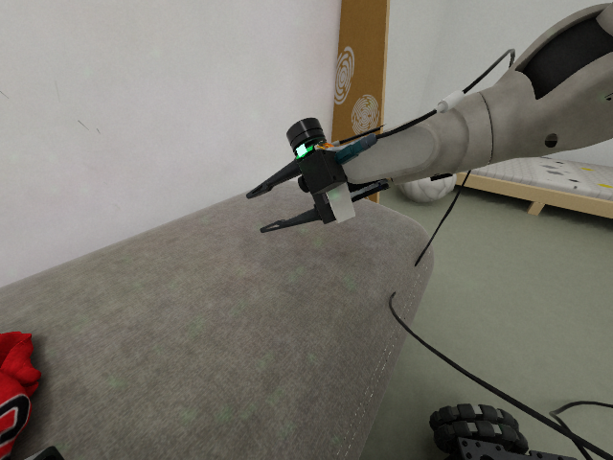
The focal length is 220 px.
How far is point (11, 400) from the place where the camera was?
166 millimetres

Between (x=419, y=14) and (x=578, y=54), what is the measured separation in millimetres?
1834

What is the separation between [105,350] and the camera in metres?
0.223

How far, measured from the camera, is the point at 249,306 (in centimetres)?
27.7

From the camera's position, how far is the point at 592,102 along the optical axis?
6.17 inches

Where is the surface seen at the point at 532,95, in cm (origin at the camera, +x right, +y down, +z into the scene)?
(18.0, -10.7, 17.8)

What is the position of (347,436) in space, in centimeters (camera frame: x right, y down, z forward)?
(4.1, 20.8, 22.5)

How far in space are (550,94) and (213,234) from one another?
43.4cm

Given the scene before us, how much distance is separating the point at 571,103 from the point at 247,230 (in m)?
0.399

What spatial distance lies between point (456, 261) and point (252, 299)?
3.306ft

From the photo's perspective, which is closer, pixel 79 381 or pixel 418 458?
pixel 79 381

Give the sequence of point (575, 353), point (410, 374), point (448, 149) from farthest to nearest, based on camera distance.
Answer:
point (575, 353) > point (410, 374) > point (448, 149)

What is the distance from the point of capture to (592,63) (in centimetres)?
15.0

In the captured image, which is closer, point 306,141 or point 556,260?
point 306,141

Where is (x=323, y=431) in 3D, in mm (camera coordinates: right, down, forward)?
(16, 191, 212)

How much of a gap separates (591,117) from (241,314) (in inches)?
14.05

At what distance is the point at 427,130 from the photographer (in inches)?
8.35

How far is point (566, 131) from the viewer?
0.177 m

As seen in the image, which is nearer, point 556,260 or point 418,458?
point 418,458

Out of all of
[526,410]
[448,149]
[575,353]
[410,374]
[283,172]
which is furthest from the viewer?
[575,353]

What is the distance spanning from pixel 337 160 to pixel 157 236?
0.368m

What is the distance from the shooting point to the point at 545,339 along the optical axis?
26.81 inches

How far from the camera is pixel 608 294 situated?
0.844 meters
